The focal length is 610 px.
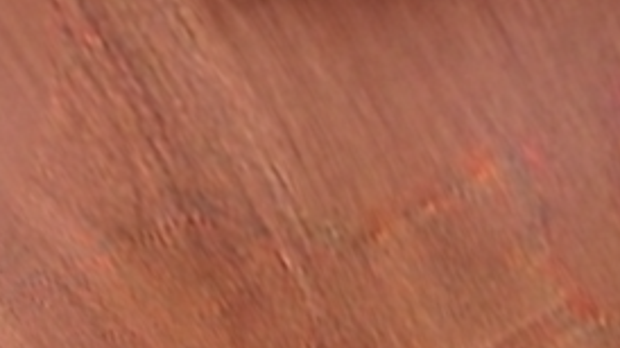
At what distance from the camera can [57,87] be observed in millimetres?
160

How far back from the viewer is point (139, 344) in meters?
0.166

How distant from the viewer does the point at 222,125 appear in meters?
0.164

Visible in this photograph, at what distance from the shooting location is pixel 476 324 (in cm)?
17.4

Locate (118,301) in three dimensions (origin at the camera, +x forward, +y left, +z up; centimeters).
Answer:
(16.5, 5.4, -3.6)

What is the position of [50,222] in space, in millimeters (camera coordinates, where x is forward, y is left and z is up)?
(162, 72, -14)

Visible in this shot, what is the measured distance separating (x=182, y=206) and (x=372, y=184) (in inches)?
2.05

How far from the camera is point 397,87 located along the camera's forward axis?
6.60 inches

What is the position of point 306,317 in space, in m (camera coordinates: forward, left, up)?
(0.170, 0.001, -0.041)

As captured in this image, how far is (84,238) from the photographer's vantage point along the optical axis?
0.163 meters

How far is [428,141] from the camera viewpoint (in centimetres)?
16.9

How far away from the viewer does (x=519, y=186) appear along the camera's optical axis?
0.565 ft

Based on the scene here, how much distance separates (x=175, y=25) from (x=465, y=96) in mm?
78

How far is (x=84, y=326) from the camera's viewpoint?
0.165m
